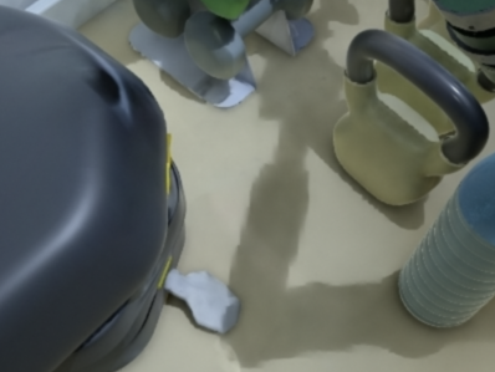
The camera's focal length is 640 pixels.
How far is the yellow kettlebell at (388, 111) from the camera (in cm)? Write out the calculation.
Physical span ≈ 17.6 cm
Edges: (345, 68), (451, 174)
Apparent span = √((451 − 345)² + (174 − 68)²) = 150 px
Distance = focal length × physical span ÷ apparent span = 640 × 17.6 ÷ 150 = 75.1 cm
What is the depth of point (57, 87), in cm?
59.1
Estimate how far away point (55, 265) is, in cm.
51.3
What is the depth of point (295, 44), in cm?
96.3
